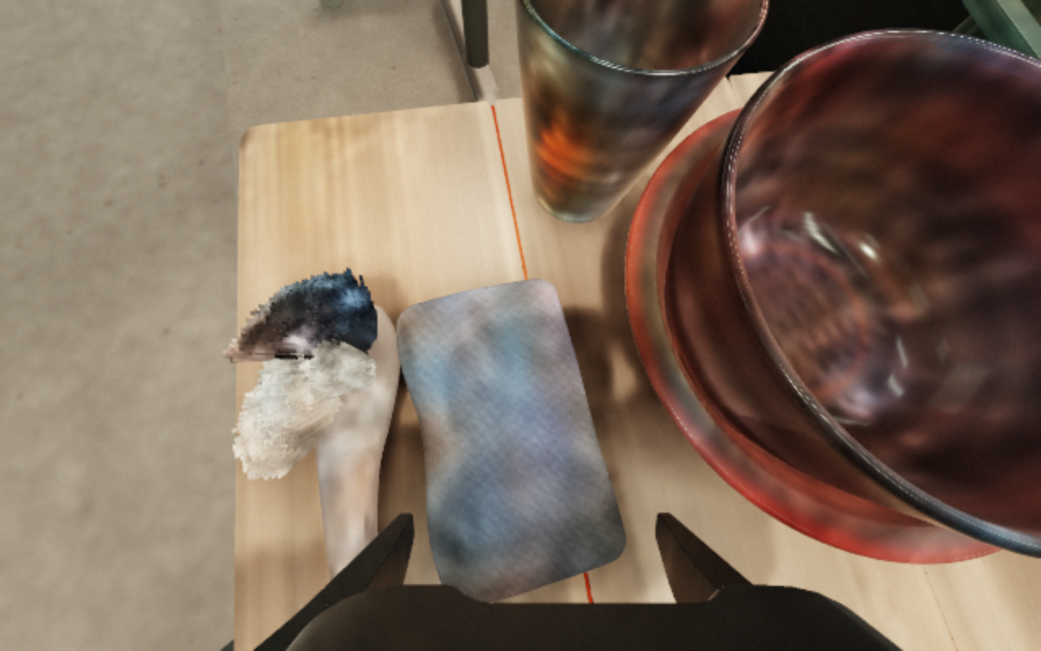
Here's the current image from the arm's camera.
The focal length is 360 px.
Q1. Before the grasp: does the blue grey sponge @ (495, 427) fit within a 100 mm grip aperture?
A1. yes

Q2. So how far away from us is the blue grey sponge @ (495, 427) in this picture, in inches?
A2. approx. 6 in

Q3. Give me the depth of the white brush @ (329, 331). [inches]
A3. approx. 5 in

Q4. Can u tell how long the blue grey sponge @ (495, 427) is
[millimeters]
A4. approx. 113 mm

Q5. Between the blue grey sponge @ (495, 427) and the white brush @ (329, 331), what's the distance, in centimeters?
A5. approx. 7 cm

